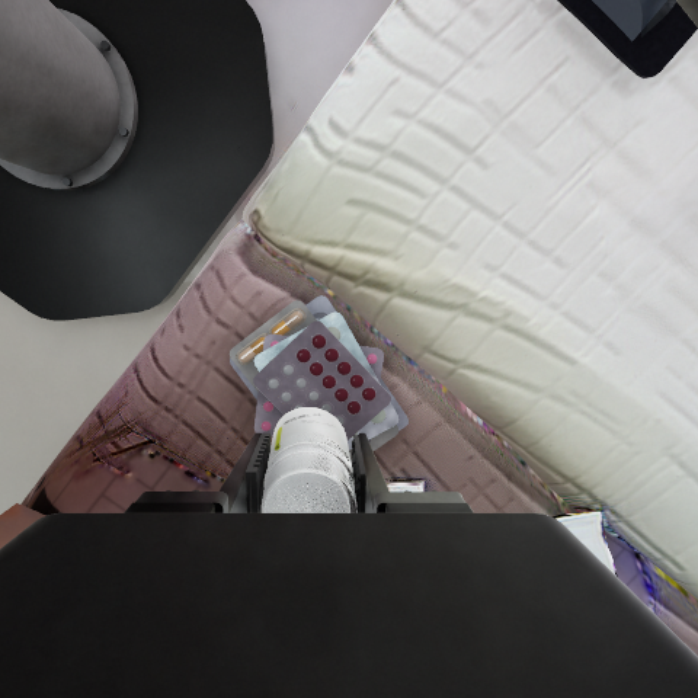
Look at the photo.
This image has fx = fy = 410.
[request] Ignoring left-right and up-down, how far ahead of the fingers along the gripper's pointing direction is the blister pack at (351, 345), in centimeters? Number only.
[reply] 5
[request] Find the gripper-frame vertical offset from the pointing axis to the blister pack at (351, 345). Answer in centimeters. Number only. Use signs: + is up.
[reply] 4
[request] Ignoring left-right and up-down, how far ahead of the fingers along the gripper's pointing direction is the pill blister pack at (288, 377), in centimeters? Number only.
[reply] 5
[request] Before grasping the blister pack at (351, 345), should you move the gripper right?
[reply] yes
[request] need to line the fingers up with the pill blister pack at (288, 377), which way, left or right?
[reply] left
